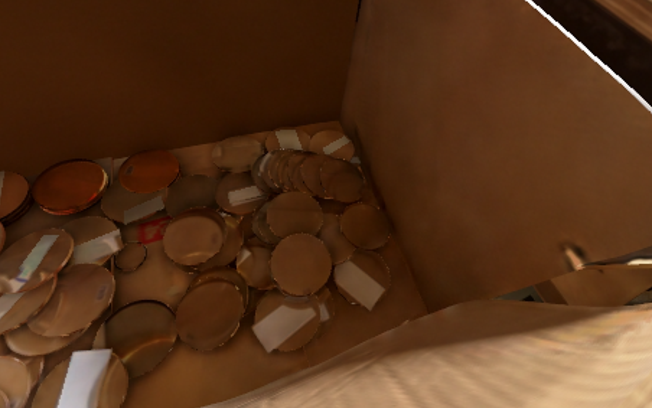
Operator: What's the range from the camera to the brown disc near (84,232), in centimetres? No need to be exact.
Robot: 22
Operator: Could you check which is nearer to the camera, the spot at (626,157) or the orange-brown disc near (139,169)?
Robot: spot at (626,157)
Operator: Tell me the distance between the camera and the spot at (113,139). Report lengths in centimetres. No need to be exact.
Robot: 25
Operator: I want to know how far the spot at (133,291) is from the camera. Report lengths in centimetres. No need to be exact.
Robot: 21
